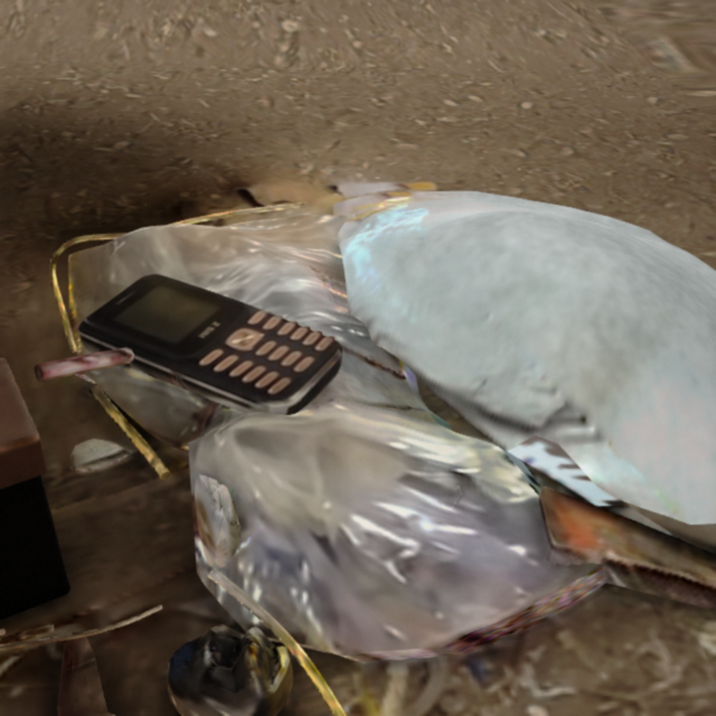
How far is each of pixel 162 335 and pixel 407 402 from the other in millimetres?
116

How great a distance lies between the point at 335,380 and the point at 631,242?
0.472 feet

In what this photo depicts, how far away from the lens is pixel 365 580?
1.028 feet

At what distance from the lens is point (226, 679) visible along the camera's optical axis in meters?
0.277

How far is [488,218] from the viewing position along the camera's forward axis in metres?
0.368

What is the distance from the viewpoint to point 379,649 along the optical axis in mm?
307

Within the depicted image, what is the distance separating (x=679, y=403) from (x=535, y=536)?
0.259 feet

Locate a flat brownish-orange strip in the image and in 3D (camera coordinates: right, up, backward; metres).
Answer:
[640, 553], at (0.110, -0.076, -0.340)

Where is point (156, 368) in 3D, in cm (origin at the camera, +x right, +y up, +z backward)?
(-8.5, -0.4, -37.0)

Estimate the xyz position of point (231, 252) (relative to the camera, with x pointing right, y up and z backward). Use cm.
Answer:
(-6.4, 5.3, -43.8)

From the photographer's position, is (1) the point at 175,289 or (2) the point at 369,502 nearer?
(2) the point at 369,502

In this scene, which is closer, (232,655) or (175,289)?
(232,655)

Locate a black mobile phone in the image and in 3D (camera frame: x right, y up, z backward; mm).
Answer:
(161,309), at (-89, 22, -396)

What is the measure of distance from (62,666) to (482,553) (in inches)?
6.16

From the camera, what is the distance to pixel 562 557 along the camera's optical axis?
1.126 ft

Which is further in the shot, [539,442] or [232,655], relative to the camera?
[539,442]

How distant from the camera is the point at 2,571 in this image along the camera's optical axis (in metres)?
0.303

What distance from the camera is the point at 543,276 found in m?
0.343

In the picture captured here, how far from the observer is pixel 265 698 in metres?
0.281
